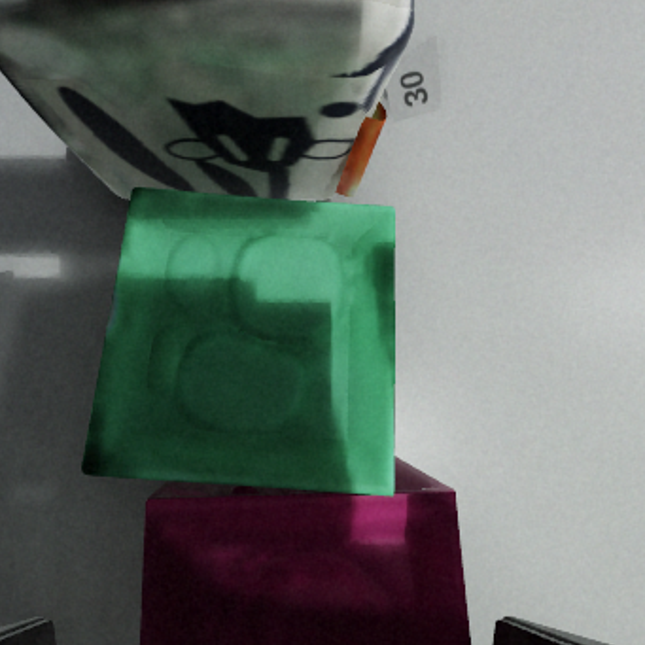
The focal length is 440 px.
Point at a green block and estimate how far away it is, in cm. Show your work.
Location: (209, 354)
Edge pixels: (106, 330), (395, 350)
Apparent size = √((395 - 106)² + (350 - 330)²) = 290 px
True size ≈ 5.3 cm
Distance = focal length × true size / apparent size = 440 × 5.3 / 290 = 8.0 cm
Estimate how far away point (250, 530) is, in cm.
7.6
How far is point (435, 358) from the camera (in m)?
0.133
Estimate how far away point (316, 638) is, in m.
0.072
